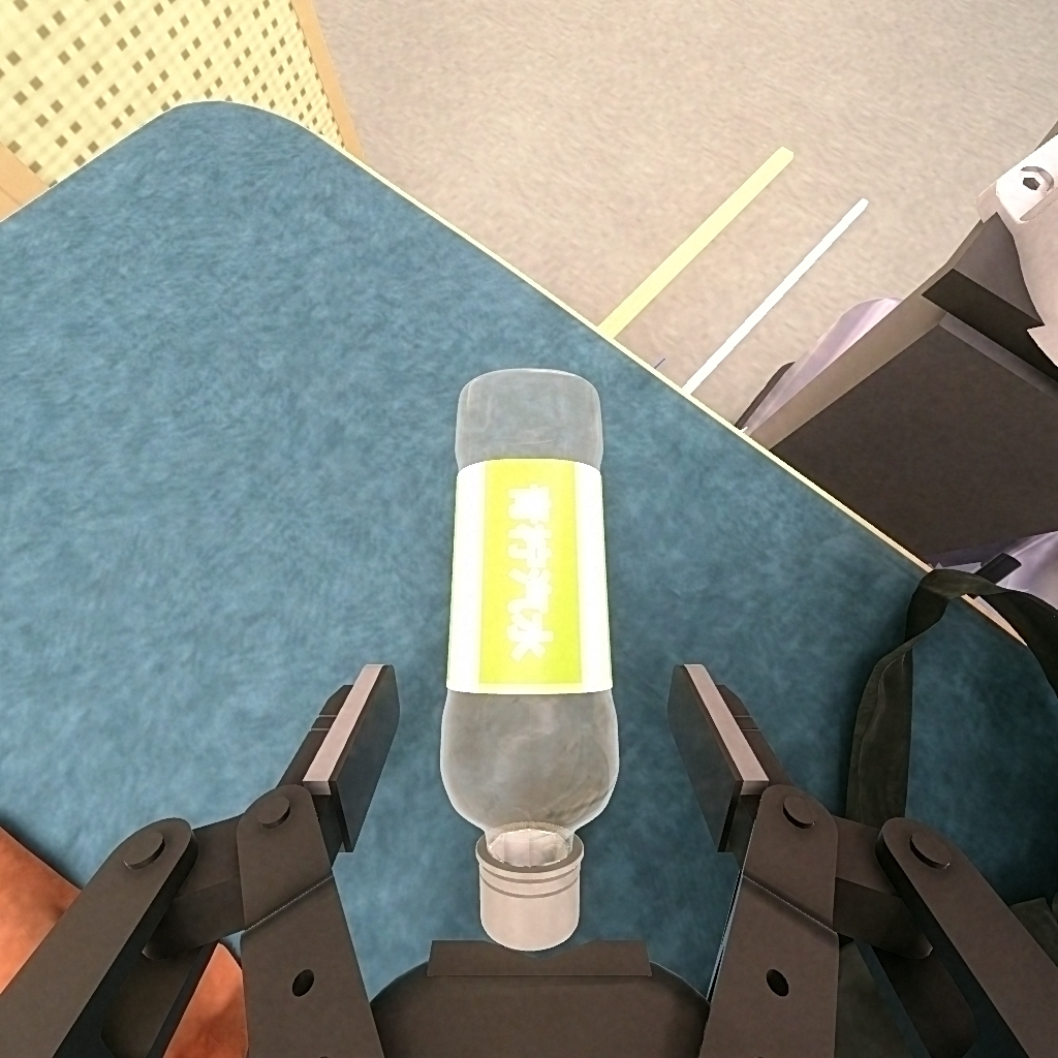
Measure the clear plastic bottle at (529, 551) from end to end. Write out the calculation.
Actual size ≈ 14.9 cm
Edges: (529, 367), (529, 866)
Apparent size = 866 - 367 = 499 px
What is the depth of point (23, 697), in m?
0.167
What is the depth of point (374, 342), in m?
0.206
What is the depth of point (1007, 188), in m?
0.208
